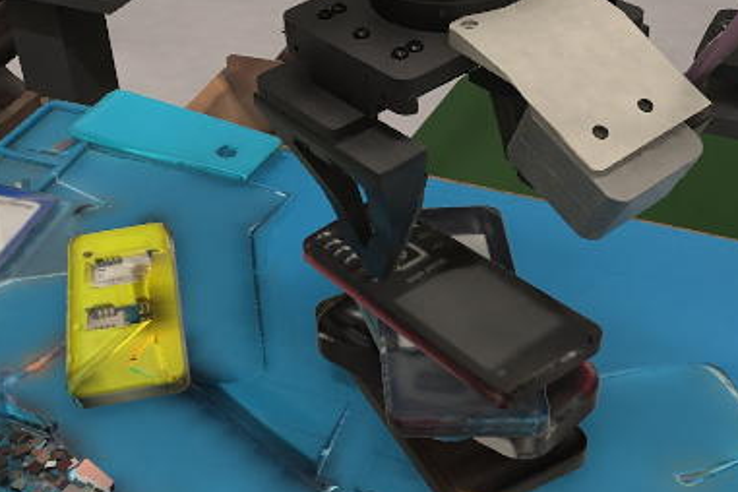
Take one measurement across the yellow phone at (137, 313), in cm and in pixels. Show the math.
Actual size ≈ 5.6 cm
Endpoints: (66, 322), (182, 308)
Size in the image = sqrt((182 - 66)^2 + (322 - 308)^2) = 117 px
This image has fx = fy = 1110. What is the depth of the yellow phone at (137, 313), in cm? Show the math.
Depth = focal length * actual size / size in the image = 1110 * 5.6 / 117 = 53.1 cm
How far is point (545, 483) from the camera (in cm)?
44.5
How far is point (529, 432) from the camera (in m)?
0.410
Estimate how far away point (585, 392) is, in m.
0.448
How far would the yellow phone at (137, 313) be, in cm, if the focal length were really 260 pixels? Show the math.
Depth = focal length * actual size / size in the image = 260 * 5.6 / 117 = 12.4 cm
